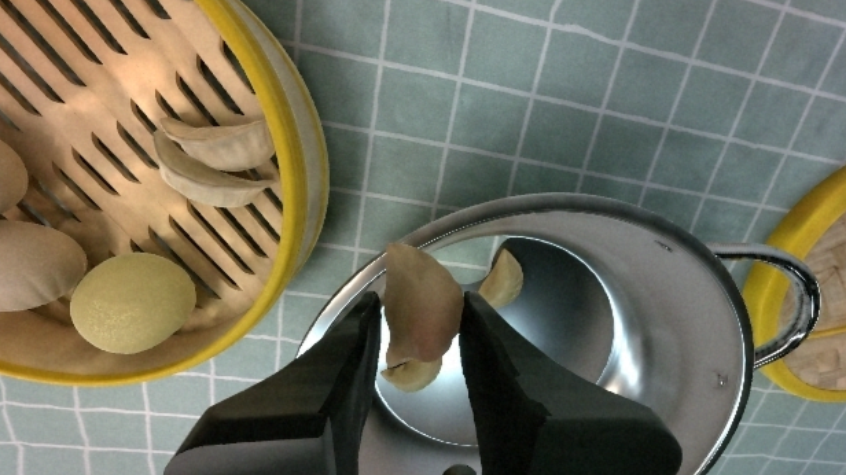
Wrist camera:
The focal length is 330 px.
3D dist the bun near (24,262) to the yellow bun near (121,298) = 41 mm
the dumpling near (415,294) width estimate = 28 mm
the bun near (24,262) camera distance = 153 mm
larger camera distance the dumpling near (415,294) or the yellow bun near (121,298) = the yellow bun
